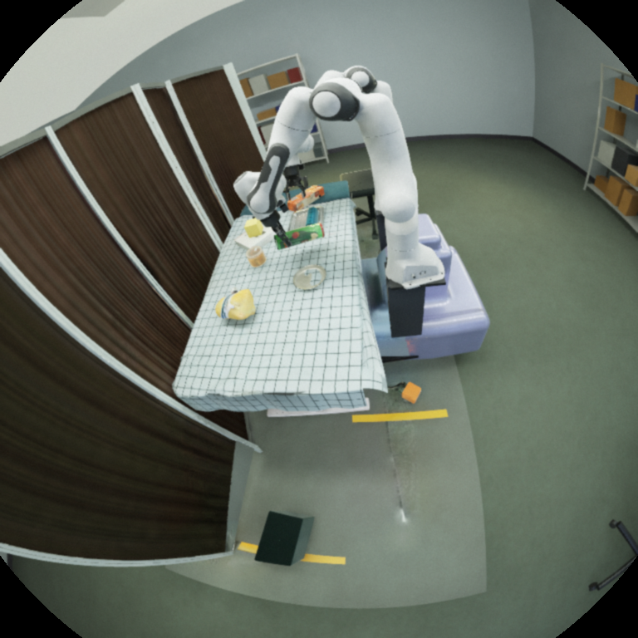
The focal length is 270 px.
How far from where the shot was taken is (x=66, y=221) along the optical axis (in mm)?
581

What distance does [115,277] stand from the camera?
81.5 centimetres

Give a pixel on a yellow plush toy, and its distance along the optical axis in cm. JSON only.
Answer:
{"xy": [227, 310], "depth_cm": 95.5}

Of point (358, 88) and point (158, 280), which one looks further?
point (158, 280)

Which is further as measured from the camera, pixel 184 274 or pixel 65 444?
pixel 184 274

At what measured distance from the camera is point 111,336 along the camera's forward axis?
70.3 cm

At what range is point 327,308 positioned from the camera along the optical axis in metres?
0.965

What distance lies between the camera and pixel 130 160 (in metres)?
0.827

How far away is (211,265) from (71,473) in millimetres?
1227

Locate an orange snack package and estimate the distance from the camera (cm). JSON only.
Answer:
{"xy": [310, 198], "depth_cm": 146.4}

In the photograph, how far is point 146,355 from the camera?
86.7 cm

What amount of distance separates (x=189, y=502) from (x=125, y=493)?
340 mm

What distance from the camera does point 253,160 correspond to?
1.901 metres

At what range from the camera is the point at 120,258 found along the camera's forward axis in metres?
0.858

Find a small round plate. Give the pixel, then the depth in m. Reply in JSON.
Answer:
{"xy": [300, 277], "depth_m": 1.103}

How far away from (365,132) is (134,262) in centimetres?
96.3

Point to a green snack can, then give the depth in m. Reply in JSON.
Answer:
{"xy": [312, 231], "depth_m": 1.069}

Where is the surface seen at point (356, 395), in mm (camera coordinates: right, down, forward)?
(111, 223, 778)

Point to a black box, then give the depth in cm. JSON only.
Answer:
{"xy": [290, 545], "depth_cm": 90.6}

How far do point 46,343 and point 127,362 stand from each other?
1.058ft

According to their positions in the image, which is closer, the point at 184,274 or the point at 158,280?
the point at 158,280

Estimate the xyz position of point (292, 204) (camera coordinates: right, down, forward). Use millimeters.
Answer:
(-152, -643, 1446)
